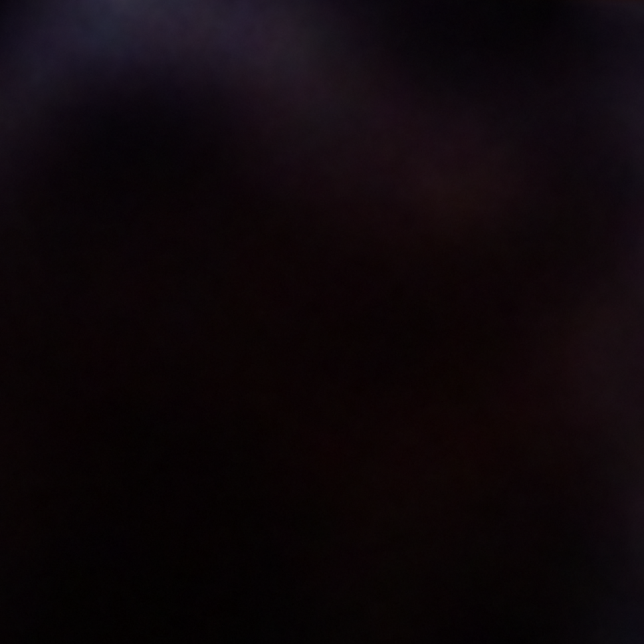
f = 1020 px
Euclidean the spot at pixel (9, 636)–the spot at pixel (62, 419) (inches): 0.7
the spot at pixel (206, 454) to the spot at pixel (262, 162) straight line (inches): 0.8
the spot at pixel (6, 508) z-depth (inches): 3.0
